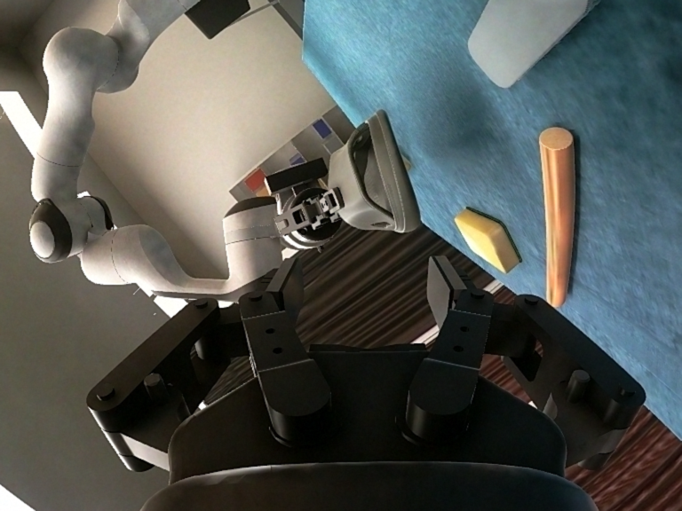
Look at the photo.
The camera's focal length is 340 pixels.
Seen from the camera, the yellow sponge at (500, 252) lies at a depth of 0.40 metres.
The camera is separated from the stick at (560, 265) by 0.26 metres.
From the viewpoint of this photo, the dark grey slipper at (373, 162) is 0.38 metres away.
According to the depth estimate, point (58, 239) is 0.45 metres from the camera.
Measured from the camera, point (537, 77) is 0.16 metres away.
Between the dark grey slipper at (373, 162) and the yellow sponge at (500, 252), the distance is 0.20 metres.
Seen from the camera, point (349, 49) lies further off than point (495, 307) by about 0.33 metres.
